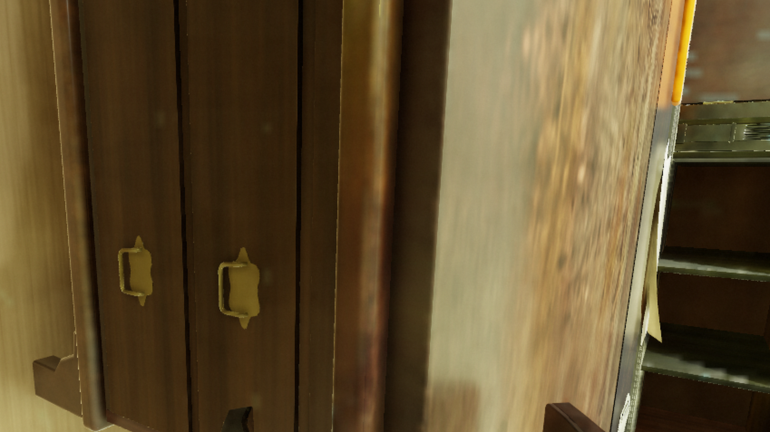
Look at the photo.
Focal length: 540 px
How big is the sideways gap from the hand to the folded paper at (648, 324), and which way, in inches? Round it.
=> Just about 12 inches right.
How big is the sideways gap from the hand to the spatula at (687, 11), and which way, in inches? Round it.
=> Just about 11 inches right.
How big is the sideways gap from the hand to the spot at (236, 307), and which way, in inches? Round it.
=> Just about 4 inches left.
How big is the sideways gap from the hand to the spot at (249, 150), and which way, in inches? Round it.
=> Just about 3 inches left.
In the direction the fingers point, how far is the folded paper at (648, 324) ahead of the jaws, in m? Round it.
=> Around 0.32 metres forward.
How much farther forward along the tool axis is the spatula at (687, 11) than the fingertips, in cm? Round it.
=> 29 centimetres more.
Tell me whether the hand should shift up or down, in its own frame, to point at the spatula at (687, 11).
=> The gripper should go up.
